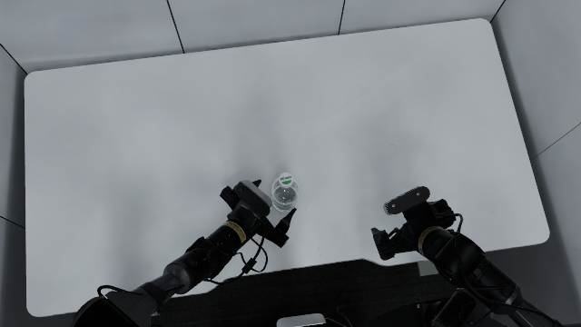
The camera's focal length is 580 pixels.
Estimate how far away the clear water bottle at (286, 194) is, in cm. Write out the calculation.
Actual span ≈ 5.7 cm
Endpoints: (272, 193), (298, 195)
Span in the image = √((298 − 272)² + (195 − 193)²) = 26 px
Distance = focal length × actual span / span in the image = 580 × 5.7 / 26 = 127.2 cm
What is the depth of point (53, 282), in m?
1.300
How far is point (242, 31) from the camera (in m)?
1.451
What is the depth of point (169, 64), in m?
1.470
